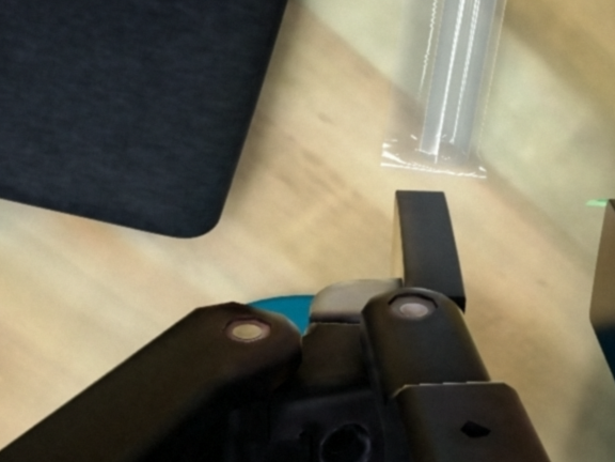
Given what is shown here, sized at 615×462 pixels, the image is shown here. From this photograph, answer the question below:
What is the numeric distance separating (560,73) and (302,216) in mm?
70

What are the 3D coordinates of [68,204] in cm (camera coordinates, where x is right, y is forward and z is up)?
(-5.3, 24.6, 0.6)

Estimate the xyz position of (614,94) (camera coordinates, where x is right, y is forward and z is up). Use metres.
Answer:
(0.069, 0.244, 0.031)

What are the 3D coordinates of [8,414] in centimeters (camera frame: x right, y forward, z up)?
(-8.1, 30.5, -5.0)

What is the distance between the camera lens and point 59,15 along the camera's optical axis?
0.736ft

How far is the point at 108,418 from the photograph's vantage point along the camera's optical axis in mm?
103

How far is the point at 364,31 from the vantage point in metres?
0.240

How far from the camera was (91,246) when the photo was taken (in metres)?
0.274

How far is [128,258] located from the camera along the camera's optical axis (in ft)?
0.904

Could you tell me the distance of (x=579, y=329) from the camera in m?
0.278

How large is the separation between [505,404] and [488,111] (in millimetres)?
157

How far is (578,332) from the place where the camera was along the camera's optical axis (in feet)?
0.914

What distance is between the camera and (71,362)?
0.294 meters

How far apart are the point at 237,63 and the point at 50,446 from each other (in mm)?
142

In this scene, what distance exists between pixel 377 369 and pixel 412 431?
1.8 cm

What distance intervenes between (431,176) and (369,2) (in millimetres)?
45

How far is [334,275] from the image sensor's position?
274mm

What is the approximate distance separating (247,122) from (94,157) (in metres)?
0.034
